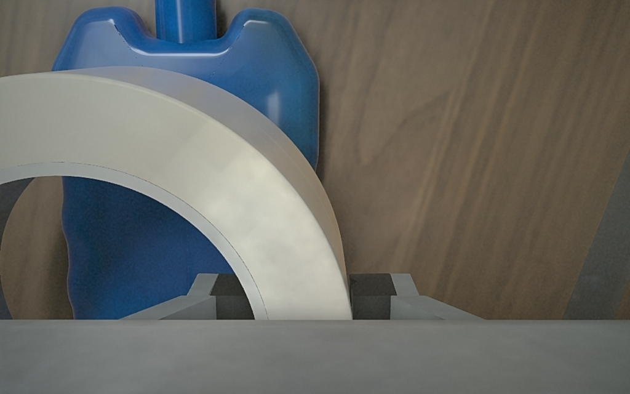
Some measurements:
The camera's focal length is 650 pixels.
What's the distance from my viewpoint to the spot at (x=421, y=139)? 239 millimetres.
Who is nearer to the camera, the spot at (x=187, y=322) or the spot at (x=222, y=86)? The spot at (x=187, y=322).
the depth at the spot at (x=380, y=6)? 227 millimetres.
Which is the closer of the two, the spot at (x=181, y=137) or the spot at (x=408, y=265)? The spot at (x=181, y=137).
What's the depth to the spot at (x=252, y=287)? 131 millimetres.
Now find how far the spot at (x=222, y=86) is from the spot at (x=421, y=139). 76 millimetres.
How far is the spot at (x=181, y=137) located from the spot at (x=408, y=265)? 145 millimetres.
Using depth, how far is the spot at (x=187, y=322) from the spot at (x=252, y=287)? 27 millimetres.
